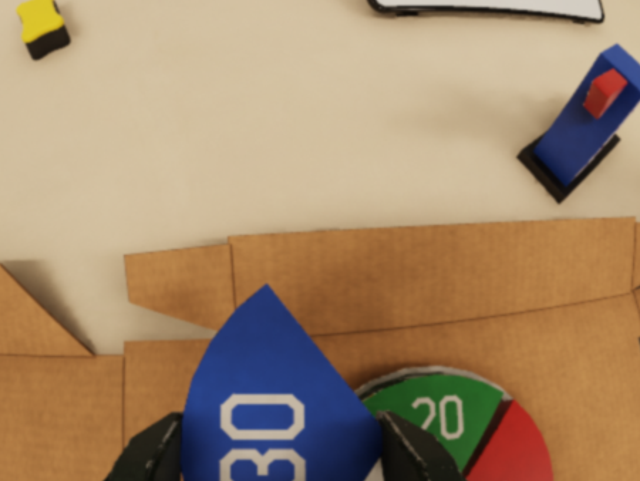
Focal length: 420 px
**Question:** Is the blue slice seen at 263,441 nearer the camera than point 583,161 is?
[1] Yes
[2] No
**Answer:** 1

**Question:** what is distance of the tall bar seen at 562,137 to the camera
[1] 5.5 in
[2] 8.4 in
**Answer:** 2

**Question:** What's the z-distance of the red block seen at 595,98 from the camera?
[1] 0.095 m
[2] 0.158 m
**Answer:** 2

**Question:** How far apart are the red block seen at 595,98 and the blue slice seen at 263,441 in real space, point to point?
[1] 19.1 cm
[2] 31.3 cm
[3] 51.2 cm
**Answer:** 1

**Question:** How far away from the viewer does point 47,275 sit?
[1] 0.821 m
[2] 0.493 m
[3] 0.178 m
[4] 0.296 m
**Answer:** 3

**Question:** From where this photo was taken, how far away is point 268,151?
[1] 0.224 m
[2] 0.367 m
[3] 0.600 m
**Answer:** 1

